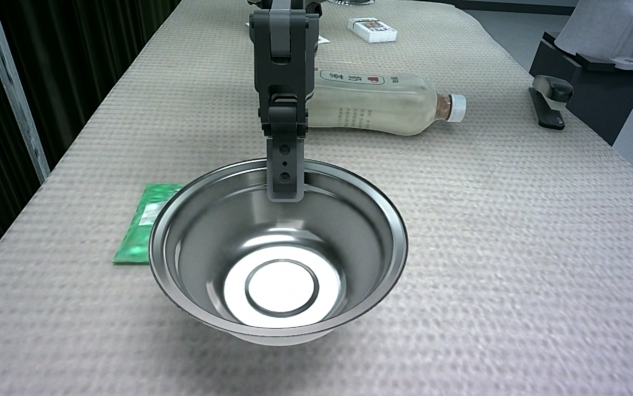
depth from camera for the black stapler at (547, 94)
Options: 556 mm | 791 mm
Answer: 556 mm
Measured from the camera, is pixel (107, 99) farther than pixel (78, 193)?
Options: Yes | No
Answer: Yes
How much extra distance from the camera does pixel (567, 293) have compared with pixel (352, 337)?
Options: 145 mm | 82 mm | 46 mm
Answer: 46 mm
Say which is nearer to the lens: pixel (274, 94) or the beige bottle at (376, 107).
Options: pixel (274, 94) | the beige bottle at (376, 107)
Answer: pixel (274, 94)
